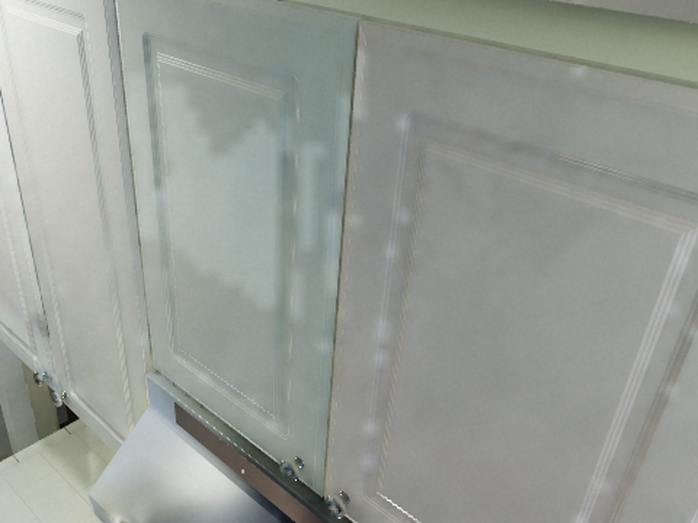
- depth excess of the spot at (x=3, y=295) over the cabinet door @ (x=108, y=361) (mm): 273
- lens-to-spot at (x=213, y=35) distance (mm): 665
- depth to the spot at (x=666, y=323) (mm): 459
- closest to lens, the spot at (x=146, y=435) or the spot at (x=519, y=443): spot at (x=519, y=443)
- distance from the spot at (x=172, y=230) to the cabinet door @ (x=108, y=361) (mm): 405
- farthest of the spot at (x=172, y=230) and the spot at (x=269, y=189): spot at (x=172, y=230)
